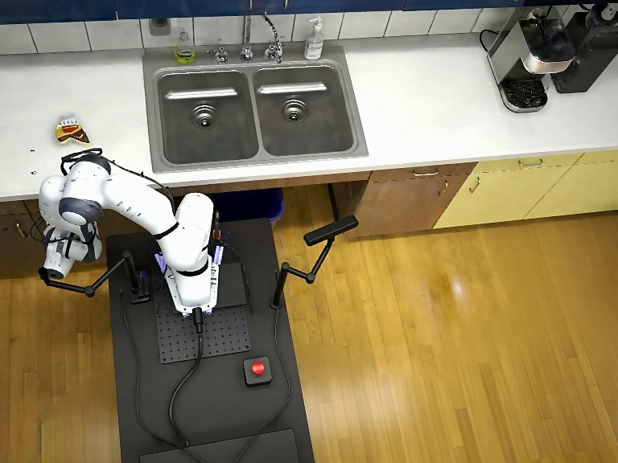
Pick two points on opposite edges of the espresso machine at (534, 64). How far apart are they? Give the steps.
Physical size ~ 41.4 cm
Endpoints: (513, 9), (547, 99)
Apparent size = sqrt((547 - 513)**2 + (99 - 9)**2) = 96 px
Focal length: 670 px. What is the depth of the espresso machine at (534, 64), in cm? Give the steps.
Distance = focal length * physical size / apparent size = 670 * 41.4 / 96 = 288.9 cm
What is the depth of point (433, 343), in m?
3.24
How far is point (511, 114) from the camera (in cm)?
280.6
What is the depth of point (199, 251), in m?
2.01
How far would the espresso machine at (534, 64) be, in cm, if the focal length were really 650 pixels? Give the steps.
Distance = focal length * physical size / apparent size = 650 * 41.4 / 96 = 280.3 cm
